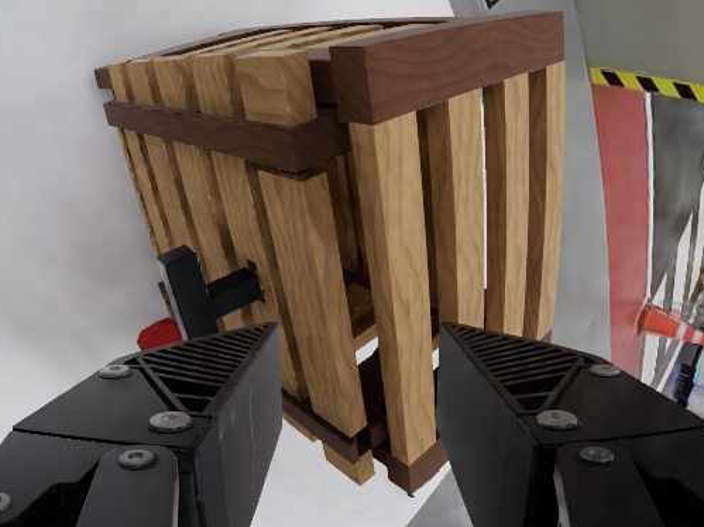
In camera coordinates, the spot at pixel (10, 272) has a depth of 27.3 centimetres.
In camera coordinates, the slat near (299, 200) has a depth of 14.7 centimetres.
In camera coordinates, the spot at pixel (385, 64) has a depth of 12.4 centimetres.
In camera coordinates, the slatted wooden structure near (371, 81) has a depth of 12.2 centimetres.
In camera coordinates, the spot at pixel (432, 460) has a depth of 20.2 centimetres.
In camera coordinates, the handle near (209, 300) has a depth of 18.1 centimetres.
